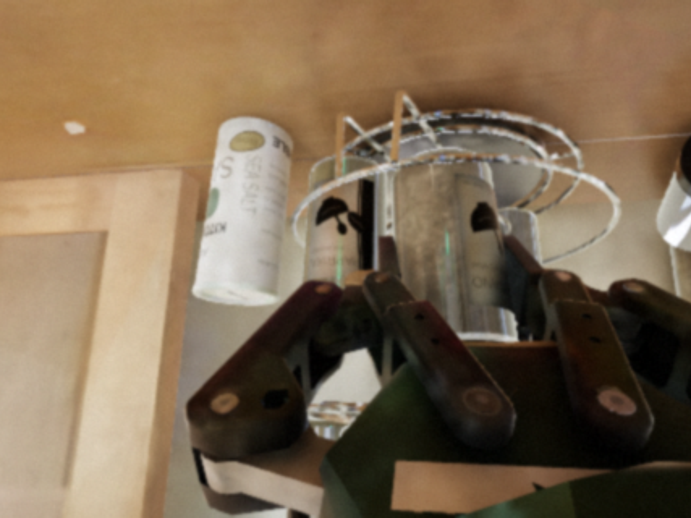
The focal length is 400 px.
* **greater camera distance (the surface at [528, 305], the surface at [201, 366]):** surface at [201, 366]
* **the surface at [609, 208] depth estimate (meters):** 0.311
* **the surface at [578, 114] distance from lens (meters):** 0.189
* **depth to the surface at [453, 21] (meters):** 0.145
